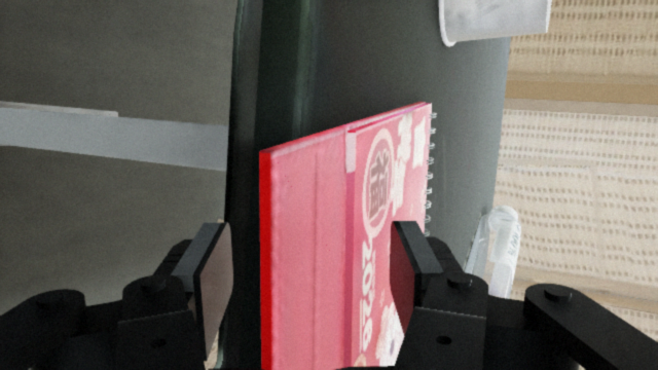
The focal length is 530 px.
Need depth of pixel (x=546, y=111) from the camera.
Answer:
120.1 centimeters.
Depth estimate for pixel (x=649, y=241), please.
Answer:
108.0 centimeters.
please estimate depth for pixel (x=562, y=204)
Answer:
115.2 centimeters.
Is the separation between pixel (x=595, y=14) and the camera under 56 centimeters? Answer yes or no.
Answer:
No.
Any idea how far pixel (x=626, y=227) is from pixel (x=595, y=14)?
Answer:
46.8 centimeters.
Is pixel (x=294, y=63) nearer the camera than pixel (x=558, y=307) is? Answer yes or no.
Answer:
No.
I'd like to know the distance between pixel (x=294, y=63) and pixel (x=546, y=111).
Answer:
112.2 centimeters.
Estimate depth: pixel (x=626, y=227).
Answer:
109.9 centimeters.
